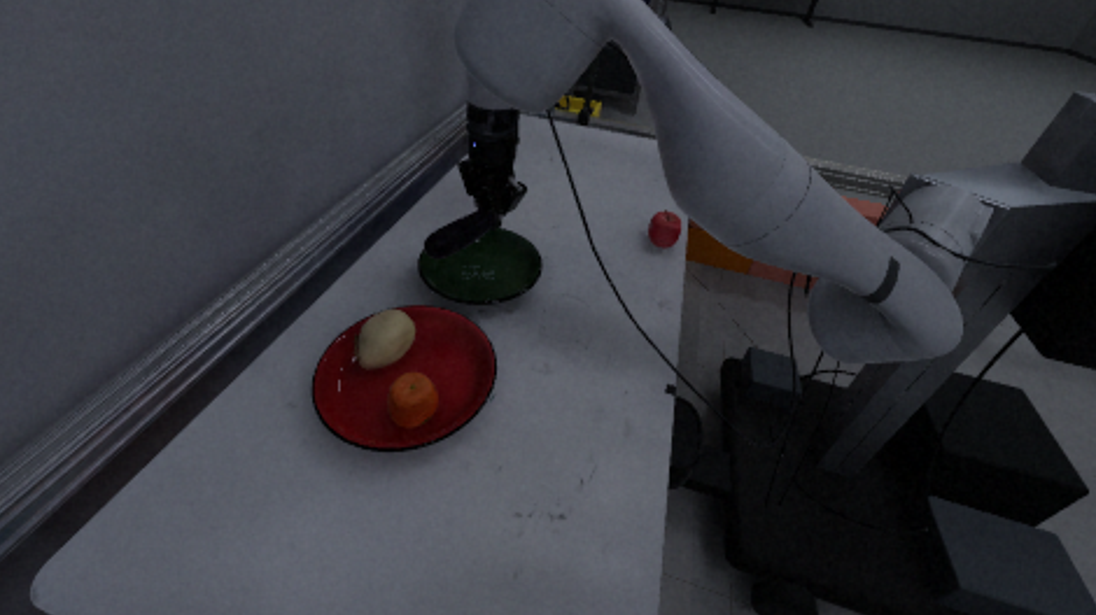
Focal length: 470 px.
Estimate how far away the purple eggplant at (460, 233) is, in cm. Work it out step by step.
True size ~ 12.2 cm
Opposite edges: (424, 252), (491, 219)
Apparent size = sqrt((491 - 424)**2 + (252 - 219)**2) = 75 px
Depth = focal length * true size / apparent size = 470 * 12.2 / 75 = 76.5 cm
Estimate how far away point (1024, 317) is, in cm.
70.4
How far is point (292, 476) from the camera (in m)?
0.550
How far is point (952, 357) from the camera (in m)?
0.801
